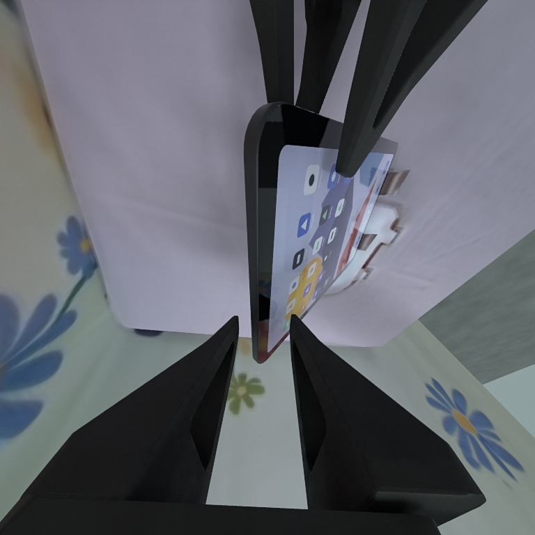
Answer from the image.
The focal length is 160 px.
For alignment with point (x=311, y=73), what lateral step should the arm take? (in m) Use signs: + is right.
+0.021

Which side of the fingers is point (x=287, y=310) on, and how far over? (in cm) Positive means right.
+1.6

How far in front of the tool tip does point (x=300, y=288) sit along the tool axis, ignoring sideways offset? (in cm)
1.5

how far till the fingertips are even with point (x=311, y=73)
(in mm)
16

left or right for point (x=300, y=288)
right

